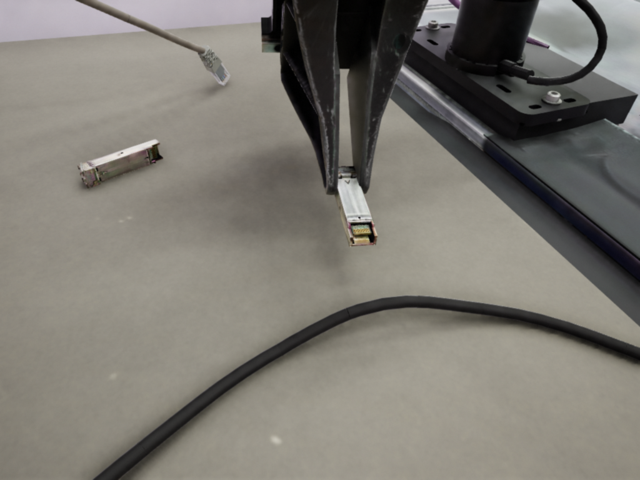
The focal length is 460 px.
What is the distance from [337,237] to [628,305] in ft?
0.57

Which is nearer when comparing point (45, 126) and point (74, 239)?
point (74, 239)

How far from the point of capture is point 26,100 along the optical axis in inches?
15.58

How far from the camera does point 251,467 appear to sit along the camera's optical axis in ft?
0.59

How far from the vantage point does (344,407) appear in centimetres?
20.1

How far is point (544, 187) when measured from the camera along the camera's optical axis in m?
0.33

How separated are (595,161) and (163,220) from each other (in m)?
0.32

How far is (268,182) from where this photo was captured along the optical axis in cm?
32.2

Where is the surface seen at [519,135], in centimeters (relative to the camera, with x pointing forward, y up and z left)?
(37.2, 8.4, -16.0)

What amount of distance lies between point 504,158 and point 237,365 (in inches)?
10.45

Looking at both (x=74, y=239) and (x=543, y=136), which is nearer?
(x=74, y=239)

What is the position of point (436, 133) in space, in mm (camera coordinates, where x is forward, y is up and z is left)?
(408, 94, -103)

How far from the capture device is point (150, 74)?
0.45 meters

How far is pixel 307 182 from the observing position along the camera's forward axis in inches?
12.74

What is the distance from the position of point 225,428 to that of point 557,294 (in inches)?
7.37

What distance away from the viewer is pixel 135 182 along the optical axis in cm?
31.6

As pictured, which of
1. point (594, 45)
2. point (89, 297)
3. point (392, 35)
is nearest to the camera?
point (392, 35)
